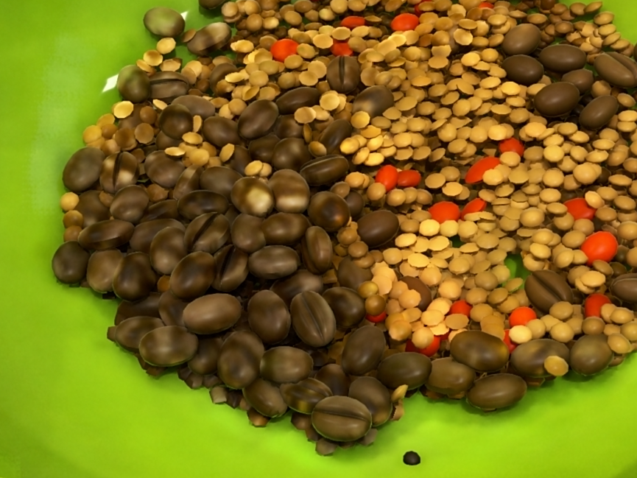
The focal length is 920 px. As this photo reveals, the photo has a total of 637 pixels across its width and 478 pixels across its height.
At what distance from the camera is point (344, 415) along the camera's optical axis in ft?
0.495

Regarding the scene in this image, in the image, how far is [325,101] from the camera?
7.46 inches

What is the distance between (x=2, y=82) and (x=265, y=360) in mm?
79

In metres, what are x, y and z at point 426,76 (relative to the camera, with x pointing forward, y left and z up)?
(0.195, -0.023, 0.034)

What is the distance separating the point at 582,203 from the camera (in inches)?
6.85

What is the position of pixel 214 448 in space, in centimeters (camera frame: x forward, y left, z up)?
(15.1, 1.7, -3.4)

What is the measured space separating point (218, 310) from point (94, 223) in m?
0.032

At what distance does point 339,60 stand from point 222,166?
3.6cm

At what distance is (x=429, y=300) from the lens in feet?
0.552

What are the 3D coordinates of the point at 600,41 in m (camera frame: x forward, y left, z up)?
(0.194, -0.059, 0.042)

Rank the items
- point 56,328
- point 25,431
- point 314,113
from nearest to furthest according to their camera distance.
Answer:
point 25,431, point 56,328, point 314,113

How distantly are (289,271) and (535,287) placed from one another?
0.045m

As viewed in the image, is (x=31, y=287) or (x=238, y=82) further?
(x=238, y=82)

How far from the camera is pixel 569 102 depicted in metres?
0.186

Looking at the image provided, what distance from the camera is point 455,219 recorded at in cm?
18.2

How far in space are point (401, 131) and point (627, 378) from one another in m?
0.068

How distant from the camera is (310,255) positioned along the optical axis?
0.171 metres

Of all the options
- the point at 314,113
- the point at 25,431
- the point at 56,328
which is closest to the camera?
the point at 25,431

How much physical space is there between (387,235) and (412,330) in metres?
0.022

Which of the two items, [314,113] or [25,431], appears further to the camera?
[314,113]

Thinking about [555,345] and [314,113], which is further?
[314,113]

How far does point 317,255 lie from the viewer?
0.559ft

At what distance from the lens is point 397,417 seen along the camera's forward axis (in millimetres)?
161
